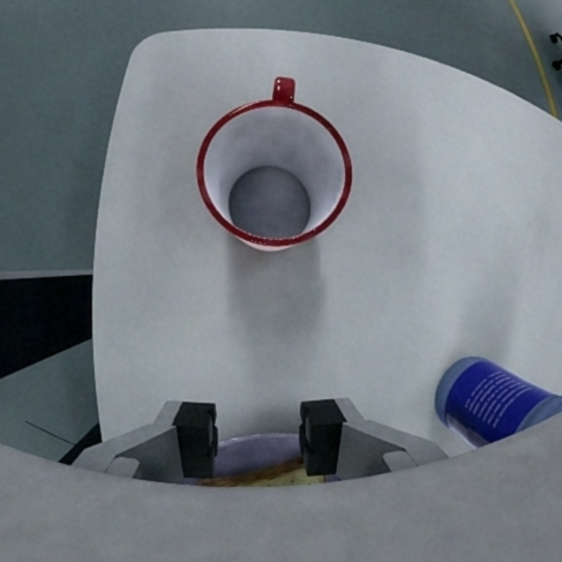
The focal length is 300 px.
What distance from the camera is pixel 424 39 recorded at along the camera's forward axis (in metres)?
0.894

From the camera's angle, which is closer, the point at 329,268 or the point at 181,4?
the point at 329,268

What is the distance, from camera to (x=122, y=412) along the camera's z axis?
0.227m

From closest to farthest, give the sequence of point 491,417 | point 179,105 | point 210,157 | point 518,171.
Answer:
point 210,157 → point 491,417 → point 179,105 → point 518,171

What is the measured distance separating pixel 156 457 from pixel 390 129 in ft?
0.903

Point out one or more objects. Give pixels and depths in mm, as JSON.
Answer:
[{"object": "red mug", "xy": [252, 180], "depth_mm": 218}]

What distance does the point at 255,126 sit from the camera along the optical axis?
0.150 meters

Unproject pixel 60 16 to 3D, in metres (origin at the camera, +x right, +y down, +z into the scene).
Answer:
(-1.021, -1.271, 0.766)

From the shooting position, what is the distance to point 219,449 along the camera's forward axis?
21.6 centimetres

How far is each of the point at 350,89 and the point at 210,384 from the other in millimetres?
280

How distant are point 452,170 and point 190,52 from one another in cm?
26.5

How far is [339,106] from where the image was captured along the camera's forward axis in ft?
0.748

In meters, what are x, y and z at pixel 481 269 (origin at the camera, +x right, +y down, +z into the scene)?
(0.190, -0.010, 0.244)

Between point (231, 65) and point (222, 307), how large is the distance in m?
0.212

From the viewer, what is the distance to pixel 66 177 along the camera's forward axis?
0.829 meters

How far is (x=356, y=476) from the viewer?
0.216ft

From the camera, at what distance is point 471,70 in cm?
91.5

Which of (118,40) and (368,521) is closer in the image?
(368,521)
